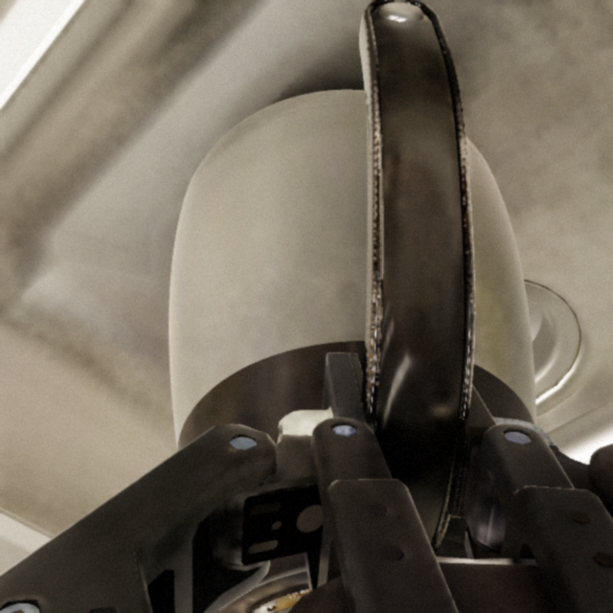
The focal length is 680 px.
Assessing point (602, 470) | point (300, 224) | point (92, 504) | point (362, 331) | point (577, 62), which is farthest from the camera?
point (92, 504)

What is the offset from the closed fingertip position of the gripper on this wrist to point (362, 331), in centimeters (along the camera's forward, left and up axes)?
(1.6, 0.6, 1.5)

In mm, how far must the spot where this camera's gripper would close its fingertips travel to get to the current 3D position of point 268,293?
52

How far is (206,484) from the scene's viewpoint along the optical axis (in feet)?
0.34

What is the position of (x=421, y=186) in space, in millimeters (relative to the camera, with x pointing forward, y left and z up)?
(145, -25, 26)

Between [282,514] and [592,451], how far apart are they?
1.294ft

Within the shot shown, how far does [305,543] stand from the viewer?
0.398ft

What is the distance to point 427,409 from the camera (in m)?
0.14

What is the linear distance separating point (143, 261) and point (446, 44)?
9.88 inches

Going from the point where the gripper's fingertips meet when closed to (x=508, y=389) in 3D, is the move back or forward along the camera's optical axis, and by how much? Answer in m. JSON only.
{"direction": "forward", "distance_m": 0.024}

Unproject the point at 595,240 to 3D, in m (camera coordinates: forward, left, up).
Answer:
(0.368, -0.157, 0.036)

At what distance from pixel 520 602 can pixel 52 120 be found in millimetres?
290

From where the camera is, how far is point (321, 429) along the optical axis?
0.12 metres

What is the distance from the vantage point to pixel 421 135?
0.494ft

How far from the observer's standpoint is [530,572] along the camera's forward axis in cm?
9.6

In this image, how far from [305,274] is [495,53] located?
172 mm

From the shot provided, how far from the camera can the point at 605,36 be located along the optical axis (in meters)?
0.29

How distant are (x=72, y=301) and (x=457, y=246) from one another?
0.30 meters

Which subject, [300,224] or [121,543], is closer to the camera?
[121,543]

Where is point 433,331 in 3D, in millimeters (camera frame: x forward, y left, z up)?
(136, -26, -5)

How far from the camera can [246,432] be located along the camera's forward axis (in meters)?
0.12

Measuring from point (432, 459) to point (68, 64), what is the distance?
196 mm

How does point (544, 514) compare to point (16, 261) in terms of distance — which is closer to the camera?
point (544, 514)

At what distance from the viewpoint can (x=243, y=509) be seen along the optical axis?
0.11 m

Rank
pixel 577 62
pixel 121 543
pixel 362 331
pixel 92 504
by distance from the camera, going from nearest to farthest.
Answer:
pixel 121 543 → pixel 362 331 → pixel 577 62 → pixel 92 504

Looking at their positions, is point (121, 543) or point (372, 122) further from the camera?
point (372, 122)

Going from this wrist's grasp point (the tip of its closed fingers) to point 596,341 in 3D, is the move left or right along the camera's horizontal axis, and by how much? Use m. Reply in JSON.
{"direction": "right", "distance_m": 0.156}
